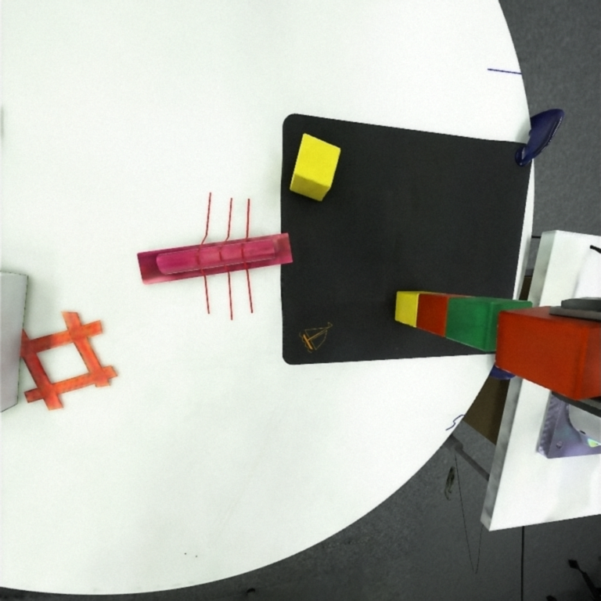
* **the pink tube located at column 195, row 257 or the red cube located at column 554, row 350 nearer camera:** the red cube
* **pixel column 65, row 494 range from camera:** 11.9 inches
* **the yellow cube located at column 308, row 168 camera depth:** 9.8 inches
